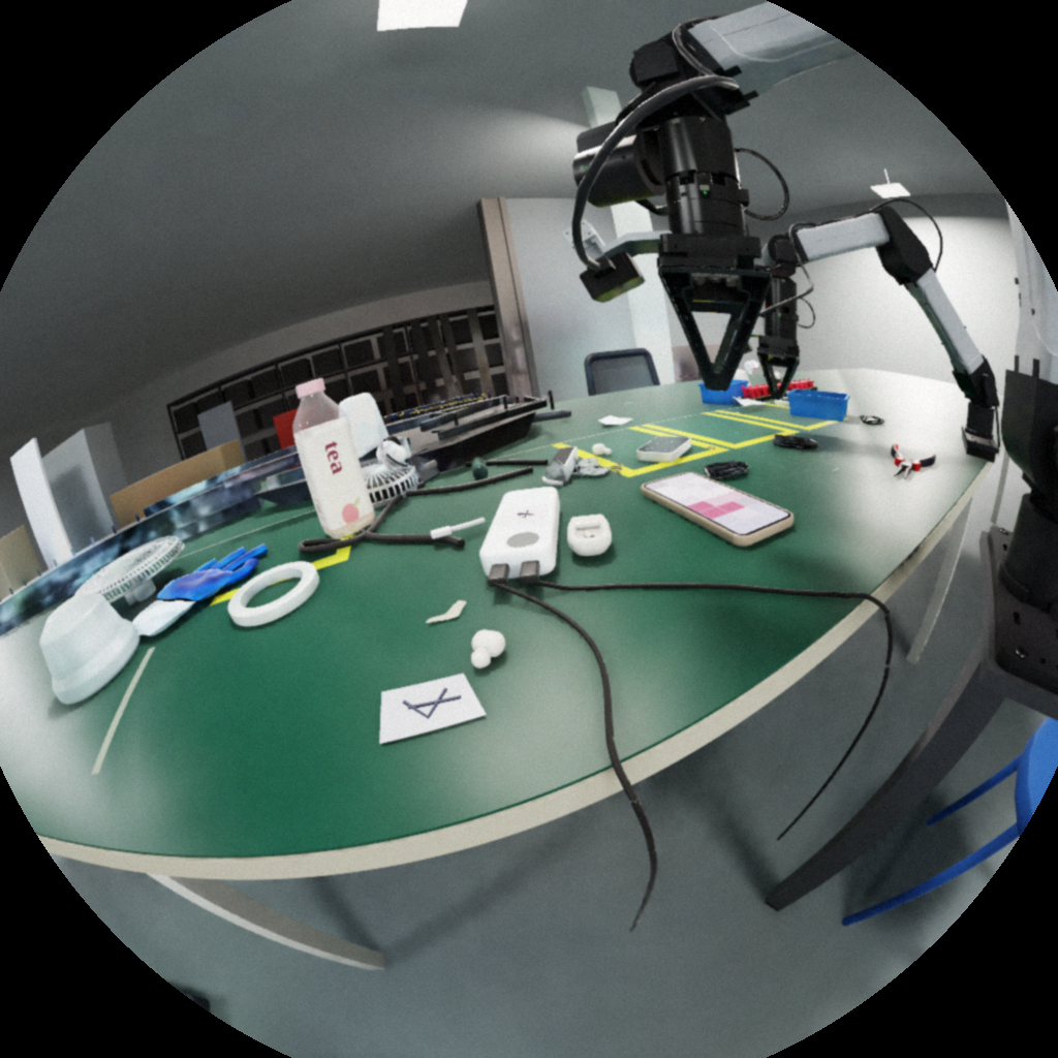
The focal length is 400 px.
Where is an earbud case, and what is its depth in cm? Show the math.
Pixel: (594, 530)
Edges: (567, 535), (611, 535)
Span in the image = 611 - 567 = 44 px
True span ≈ 3.7 cm
Distance from the camera = focal length * true span / span in the image = 400 * 3.7 / 44 = 33.6 cm
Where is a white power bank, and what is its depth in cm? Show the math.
Pixel: (508, 534)
Edges: (485, 536), (557, 536)
Span in the image = 557 - 485 = 72 px
True span ≈ 6.3 cm
Distance from the camera = focal length * true span / span in the image = 400 * 6.3 / 72 = 35.0 cm
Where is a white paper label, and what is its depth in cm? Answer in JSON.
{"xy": [453, 693], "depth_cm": 21.5}
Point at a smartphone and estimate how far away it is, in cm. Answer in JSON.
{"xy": [691, 492], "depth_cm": 40.0}
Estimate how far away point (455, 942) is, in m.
0.471
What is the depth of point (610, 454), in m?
0.613
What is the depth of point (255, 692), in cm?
22.8
